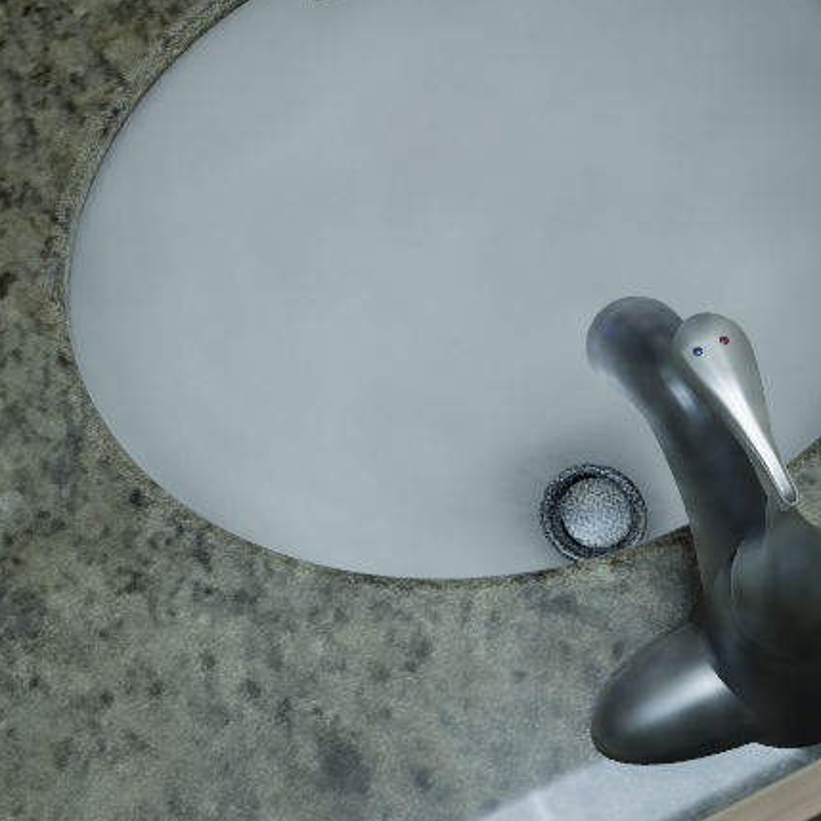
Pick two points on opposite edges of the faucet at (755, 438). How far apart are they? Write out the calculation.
Actual size ≈ 12.4 cm
Endpoints: (726, 317), (810, 658)
Size in the image = √((810 - 726)² + (658 - 317)²) = 351 px
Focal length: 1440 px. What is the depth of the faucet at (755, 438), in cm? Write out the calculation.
Depth = focal length · actual size / size in the image = 1440 · 12.4 / 351 = 50.9 cm
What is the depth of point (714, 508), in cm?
53.8
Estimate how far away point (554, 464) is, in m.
0.777
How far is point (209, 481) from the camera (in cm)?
73.4
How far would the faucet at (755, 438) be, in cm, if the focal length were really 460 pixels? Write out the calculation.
Depth = focal length · actual size / size in the image = 460 · 12.4 / 351 = 16.3 cm
